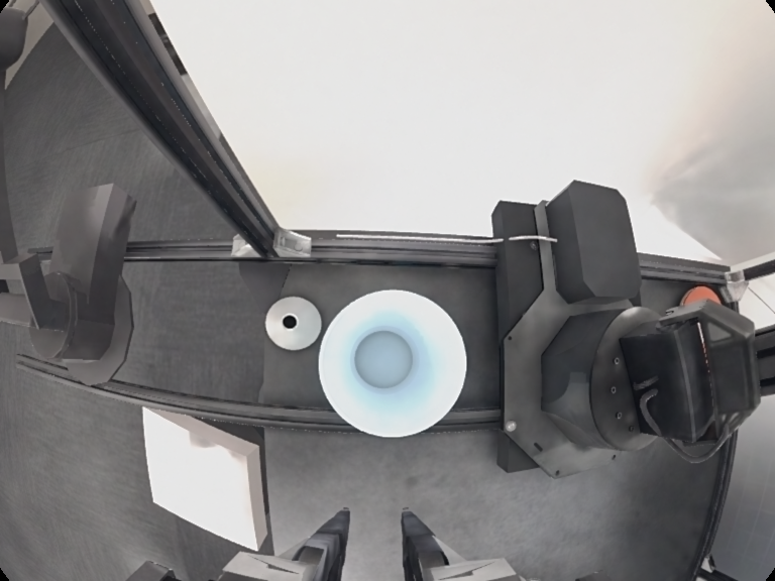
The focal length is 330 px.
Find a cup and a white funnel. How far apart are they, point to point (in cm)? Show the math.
Cup: pixel (406, 376), depth: about 31.0 cm
White funnel: pixel (297, 306), depth: about 30.6 cm
Offset across the image: about 12.5 cm
Depth offset = 31.0 - 30.6 = 0.4 cm
Total distance = sqrt(offset across the image^2 + depth offset^2) = sqrt(12.5^2 + 0.4^2) = 12.5 cm
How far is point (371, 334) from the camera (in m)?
0.315
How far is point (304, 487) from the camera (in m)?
0.285
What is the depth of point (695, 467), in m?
0.310
